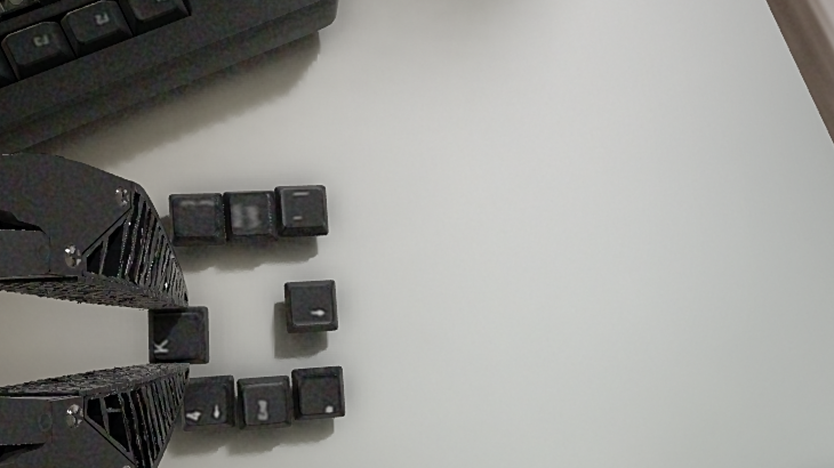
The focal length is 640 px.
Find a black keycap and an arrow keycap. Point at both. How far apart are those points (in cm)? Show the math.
Black keycap: at (253, 223), depth: about 21.7 cm
Arrow keycap: at (317, 299), depth: about 22.0 cm
Gap across the image: about 3.4 cm
Depth gap = 22.0 - 21.7 = 0.3 cm
Distance = sqrt(gap across the image^2 + depth gap^2) = sqrt(3.4^2 + 0.3^2) = 3.4 cm
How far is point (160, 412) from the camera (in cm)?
16.6
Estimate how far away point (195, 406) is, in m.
0.213
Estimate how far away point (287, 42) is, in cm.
22.3
